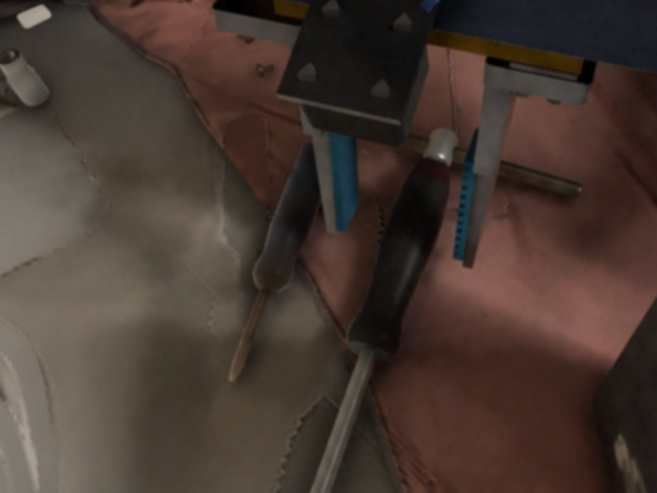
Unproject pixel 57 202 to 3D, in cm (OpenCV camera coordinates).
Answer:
(-11.2, -1.9, 30.6)

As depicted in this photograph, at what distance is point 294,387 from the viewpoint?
0.250 m

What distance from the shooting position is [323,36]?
0.486 ft

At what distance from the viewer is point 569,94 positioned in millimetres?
160

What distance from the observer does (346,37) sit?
0.147 meters

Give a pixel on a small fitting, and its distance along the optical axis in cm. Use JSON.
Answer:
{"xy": [16, 69], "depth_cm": 31.7}

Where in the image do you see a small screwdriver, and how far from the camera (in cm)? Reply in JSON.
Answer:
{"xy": [286, 239], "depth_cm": 26.6}

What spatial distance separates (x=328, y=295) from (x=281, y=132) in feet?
0.272

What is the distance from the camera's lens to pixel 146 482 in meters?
0.241

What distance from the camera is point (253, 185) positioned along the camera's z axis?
29.4 centimetres

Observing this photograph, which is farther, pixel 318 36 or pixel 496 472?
pixel 496 472

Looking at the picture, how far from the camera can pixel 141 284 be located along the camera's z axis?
280 mm

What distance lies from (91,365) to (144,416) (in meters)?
0.030

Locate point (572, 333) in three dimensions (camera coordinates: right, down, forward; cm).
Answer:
(8.8, 3.1, 24.3)

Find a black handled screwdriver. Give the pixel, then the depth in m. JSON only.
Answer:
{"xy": [398, 279], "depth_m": 0.242}

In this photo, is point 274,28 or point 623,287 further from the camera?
point 623,287

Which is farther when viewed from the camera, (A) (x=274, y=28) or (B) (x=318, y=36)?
(A) (x=274, y=28)

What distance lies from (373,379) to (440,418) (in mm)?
27

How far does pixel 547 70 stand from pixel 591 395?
0.124m

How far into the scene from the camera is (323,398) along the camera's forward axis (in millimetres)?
247
